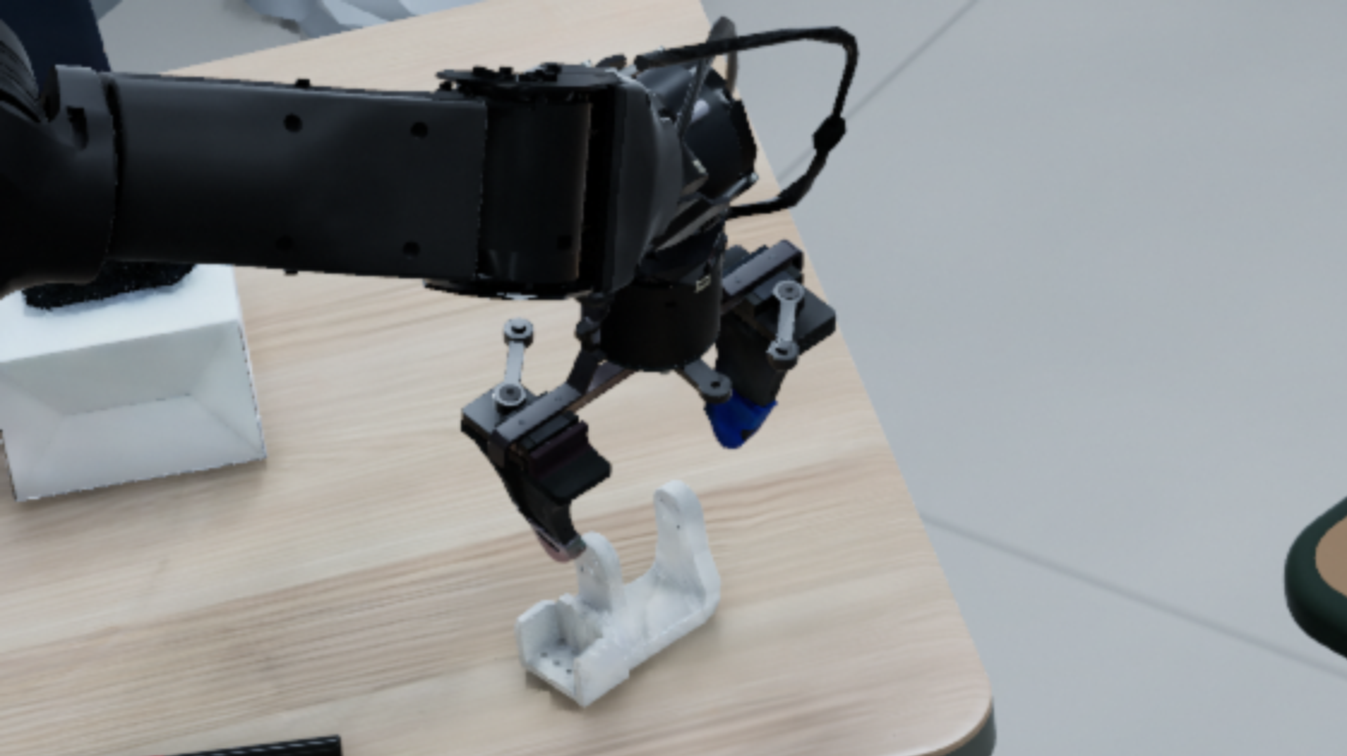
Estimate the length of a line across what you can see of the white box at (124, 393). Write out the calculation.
True size ≈ 8.4 cm
Edge pixels: (108, 298), (139, 479)
Size in pixels = √((139 − 108)² + (479 − 298)²) = 184 px
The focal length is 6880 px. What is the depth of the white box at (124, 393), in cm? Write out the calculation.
Depth = focal length × true size ÷ size in pixels = 6880 × 8.4 ÷ 184 = 314.1 cm
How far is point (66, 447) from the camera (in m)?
3.008
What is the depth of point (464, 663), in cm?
291.0
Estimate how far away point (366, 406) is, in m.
3.053
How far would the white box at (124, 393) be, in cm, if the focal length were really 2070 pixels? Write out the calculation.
Depth = focal length × true size ÷ size in pixels = 2070 × 8.4 ÷ 184 = 94.5 cm
